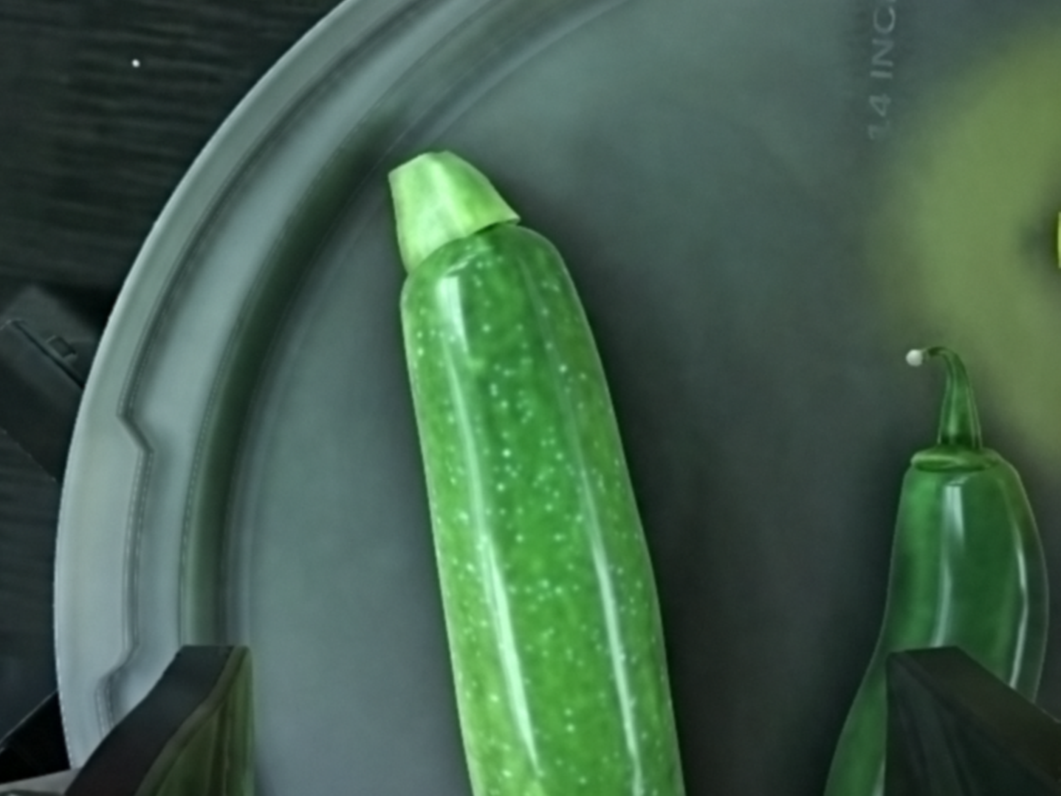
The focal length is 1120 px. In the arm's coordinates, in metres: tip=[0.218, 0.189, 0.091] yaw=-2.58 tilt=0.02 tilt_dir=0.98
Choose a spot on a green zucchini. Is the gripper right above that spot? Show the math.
Green zucchini: at (541, 548)
Spot straight below the gripper: (529, 556)
Error right in the picture: about 0.002 m
Error up in the picture: about 0.001 m
Picture right, in the arm's axes = (cos(yaw), sin(yaw)) = (cos(-2.58), sin(-2.58)) = (-0.846, -0.533)
Picture up, in the arm's axes = (-sin(yaw), cos(yaw)) = (0.533, -0.846)
Move = error right * picture right + error up * picture up = 0.002 * (-0.846, -0.533) + 0.001 * (0.533, -0.846) = (-0.001, -0.002) m
New position = tip + move = (0.218, 0.189) + (-0.001, -0.002) = (0.217, 0.187) m
Distance to move = sqrt((-0.001)^2 + (-0.002)^2) = 0.002 m
Lined up (within 0.02 m)? 0.002 < 0.02, so yes
